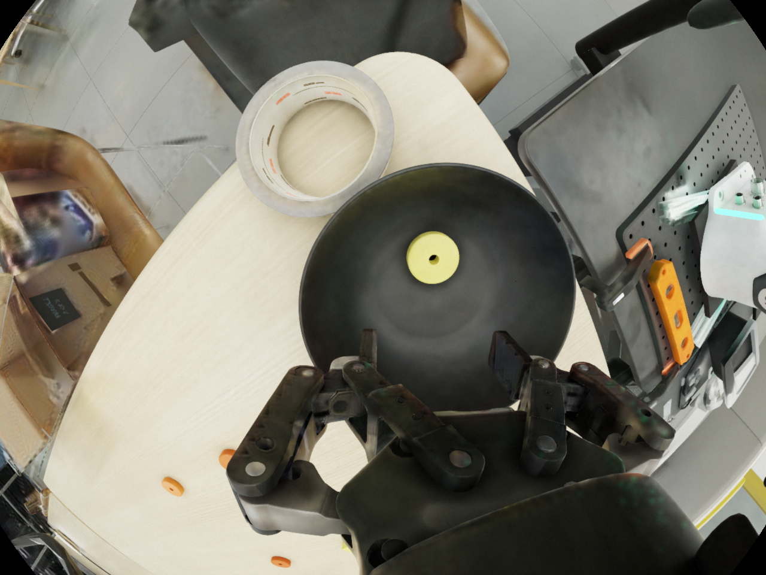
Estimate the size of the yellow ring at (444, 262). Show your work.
Physical size ≈ 3.7 cm
Edge pixels: (414, 276), (451, 239)
Size in pixels = √((451 − 414)² + (276 − 239)²) = 52 px
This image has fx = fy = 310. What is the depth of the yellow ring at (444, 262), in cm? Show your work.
Distance = focal length × physical size / size in pixels = 310 × 3.7 / 52 = 22.1 cm
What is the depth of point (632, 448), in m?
0.071
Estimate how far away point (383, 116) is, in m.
0.155
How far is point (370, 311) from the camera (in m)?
0.236
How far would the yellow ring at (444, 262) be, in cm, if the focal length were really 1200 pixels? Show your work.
Distance = focal length × physical size / size in pixels = 1200 × 3.7 / 52 = 85.4 cm
